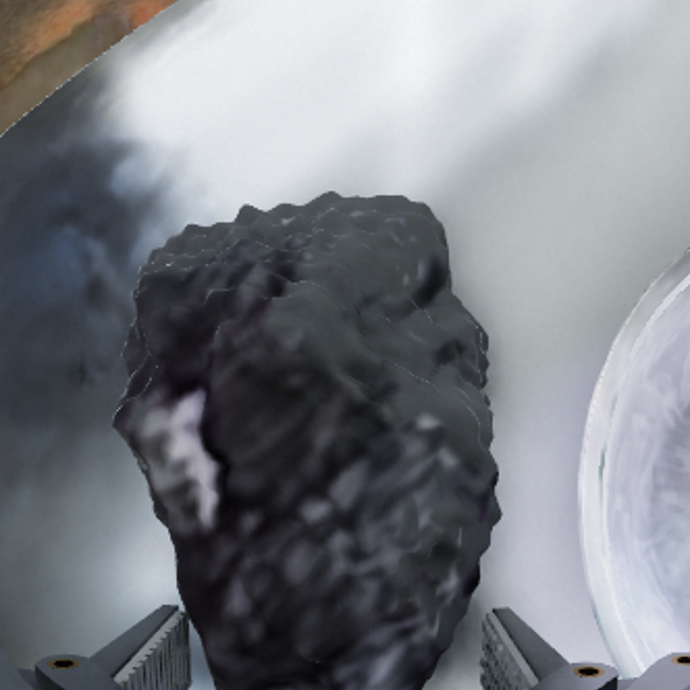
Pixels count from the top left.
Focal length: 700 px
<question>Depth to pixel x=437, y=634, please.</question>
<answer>It's 0.177 meters away.</answer>
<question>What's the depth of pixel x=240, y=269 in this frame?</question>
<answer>0.200 meters or so.</answer>
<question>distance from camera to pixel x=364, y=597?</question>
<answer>The camera is 0.169 meters from pixel x=364, y=597.</answer>
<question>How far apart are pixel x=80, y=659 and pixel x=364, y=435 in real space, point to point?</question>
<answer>0.089 meters or so.</answer>
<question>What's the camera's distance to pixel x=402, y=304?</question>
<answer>Pixel x=402, y=304 sits about 0.203 meters away.</answer>
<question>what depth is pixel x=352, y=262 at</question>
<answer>0.199 meters.</answer>
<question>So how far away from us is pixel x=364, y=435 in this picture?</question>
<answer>The camera is 0.176 meters from pixel x=364, y=435.</answer>
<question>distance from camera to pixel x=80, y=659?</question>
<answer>The camera is 0.118 meters from pixel x=80, y=659.</answer>
